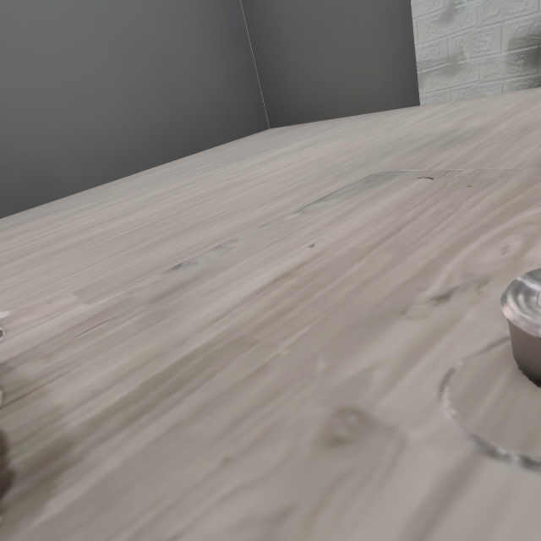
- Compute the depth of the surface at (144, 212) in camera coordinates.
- 908 mm
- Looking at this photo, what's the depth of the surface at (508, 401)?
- 221 mm
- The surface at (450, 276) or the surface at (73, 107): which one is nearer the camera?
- The surface at (450, 276)
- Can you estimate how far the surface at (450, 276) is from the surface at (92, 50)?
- 1583 mm
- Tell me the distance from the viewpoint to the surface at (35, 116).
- 1400 mm
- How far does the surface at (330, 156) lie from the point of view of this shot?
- 987 mm
